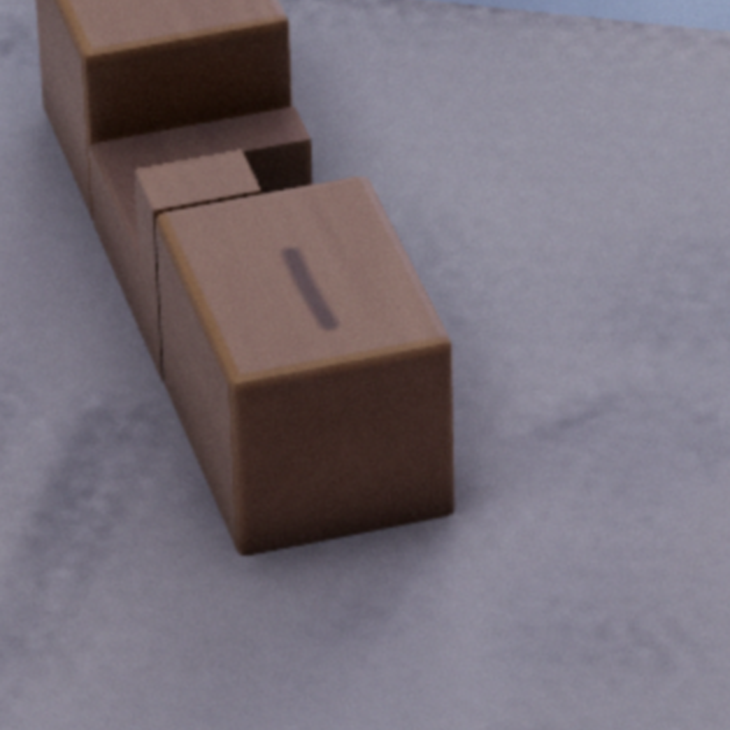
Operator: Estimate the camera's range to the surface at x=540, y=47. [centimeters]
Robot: 52.8 centimetres
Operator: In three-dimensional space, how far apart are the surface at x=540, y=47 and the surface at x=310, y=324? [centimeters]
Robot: 6.9 centimetres
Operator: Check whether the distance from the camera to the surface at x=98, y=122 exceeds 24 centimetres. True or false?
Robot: True
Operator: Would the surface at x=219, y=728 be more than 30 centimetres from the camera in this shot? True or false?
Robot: True
